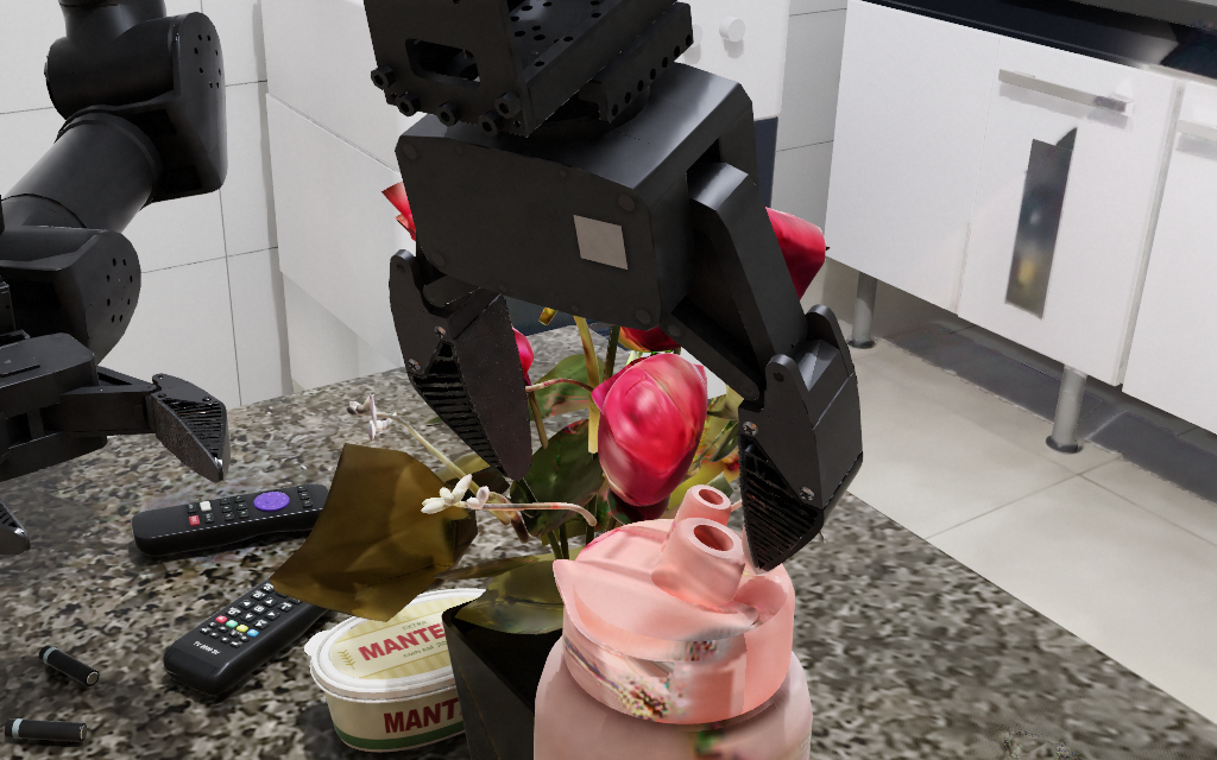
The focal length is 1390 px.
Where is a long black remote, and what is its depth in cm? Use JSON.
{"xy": [270, 620], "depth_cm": 85.1}
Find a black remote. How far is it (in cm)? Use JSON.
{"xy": [237, 515], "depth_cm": 95.8}
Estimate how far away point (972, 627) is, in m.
0.901
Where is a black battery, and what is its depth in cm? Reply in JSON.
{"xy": [67, 730], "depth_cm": 77.5}
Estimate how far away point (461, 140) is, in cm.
35.2
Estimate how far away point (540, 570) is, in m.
0.696
